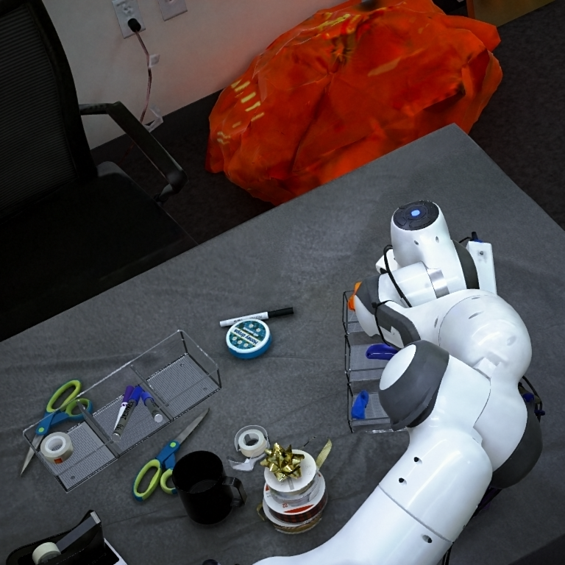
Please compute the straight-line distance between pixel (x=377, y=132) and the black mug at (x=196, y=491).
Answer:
143 cm
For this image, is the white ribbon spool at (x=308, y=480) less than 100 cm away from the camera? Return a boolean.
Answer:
false
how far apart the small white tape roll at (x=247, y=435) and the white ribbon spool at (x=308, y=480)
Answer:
20 cm
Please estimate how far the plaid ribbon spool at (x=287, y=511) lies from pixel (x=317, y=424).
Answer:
21 cm
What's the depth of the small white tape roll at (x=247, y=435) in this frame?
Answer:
247 cm
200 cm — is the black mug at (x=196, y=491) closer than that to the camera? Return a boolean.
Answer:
false
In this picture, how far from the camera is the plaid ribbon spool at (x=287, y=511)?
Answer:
232 cm
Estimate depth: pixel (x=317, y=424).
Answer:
249 cm
